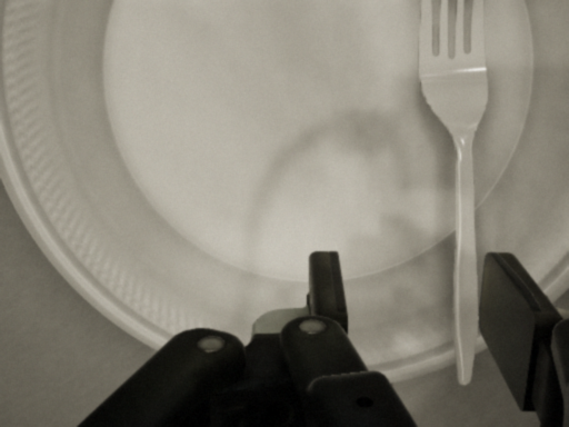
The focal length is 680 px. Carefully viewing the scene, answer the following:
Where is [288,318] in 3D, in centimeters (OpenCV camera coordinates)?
(0.1, 2.2, 14.1)

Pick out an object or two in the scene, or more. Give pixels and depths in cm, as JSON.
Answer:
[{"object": "white fork", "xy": [457, 79], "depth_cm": 24.1}]

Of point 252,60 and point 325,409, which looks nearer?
point 325,409

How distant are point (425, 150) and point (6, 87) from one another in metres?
0.148

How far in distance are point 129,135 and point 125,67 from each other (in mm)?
25

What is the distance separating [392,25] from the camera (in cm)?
23.9

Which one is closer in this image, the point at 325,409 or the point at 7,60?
the point at 325,409

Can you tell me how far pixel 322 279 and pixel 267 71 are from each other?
114 millimetres

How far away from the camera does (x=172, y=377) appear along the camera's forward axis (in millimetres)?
111

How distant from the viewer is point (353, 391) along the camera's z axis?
10.0cm

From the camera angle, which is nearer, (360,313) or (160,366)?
(160,366)

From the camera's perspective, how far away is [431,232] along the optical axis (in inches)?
10.43

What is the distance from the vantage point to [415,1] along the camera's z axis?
0.236 metres

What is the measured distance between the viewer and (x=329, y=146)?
25.3 centimetres

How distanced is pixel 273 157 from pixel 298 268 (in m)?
0.046

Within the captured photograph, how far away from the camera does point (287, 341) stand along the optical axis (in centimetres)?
12.2

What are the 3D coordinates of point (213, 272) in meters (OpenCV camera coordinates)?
(-0.027, 0.023, 0.266)

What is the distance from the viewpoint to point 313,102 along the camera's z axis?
0.248m
